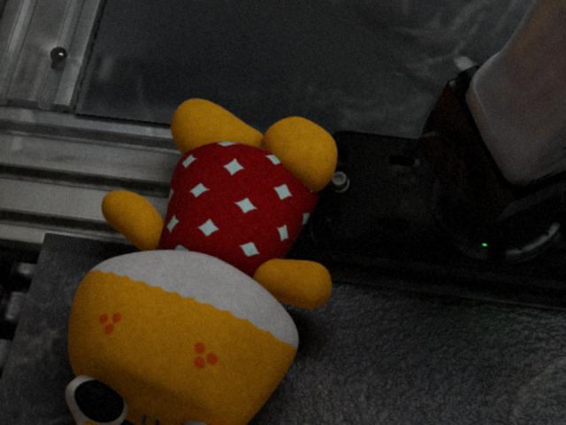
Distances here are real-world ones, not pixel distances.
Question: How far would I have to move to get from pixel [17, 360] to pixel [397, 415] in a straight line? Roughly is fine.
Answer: 21 centimetres.

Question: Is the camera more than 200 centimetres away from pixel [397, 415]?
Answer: No.

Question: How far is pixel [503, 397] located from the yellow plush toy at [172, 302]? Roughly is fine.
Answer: 19 centimetres.

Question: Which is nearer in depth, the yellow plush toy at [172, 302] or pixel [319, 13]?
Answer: The yellow plush toy at [172, 302].

